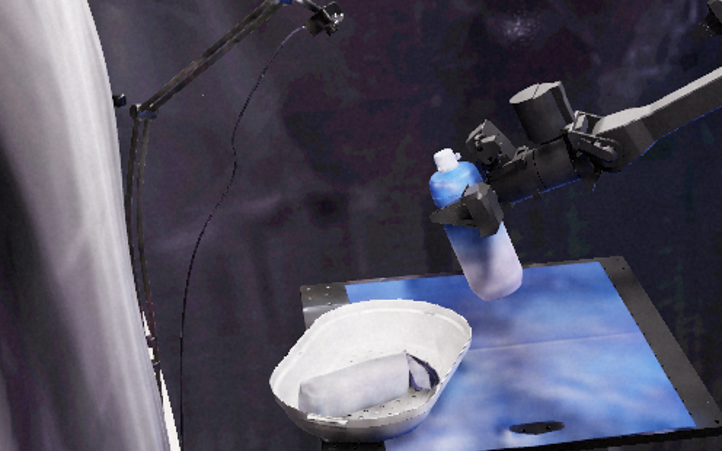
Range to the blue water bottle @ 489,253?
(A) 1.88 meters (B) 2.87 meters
A
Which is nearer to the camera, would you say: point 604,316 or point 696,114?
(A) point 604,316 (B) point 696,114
B
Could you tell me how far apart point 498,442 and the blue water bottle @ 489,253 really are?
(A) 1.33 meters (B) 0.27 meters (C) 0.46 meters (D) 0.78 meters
B
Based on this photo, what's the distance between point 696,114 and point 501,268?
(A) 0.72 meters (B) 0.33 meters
B
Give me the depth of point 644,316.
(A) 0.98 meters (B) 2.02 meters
B
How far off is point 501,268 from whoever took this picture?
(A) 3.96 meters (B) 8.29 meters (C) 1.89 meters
C
